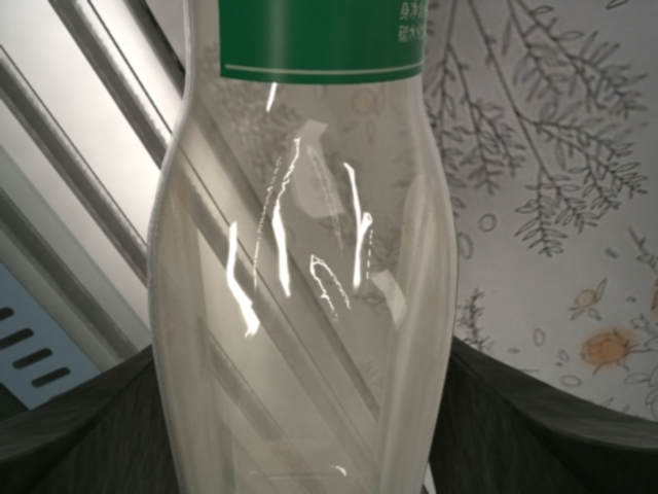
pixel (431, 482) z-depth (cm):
24.1
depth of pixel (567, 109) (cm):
15.9
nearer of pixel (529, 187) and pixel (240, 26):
pixel (240, 26)
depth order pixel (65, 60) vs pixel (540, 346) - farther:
pixel (540, 346)
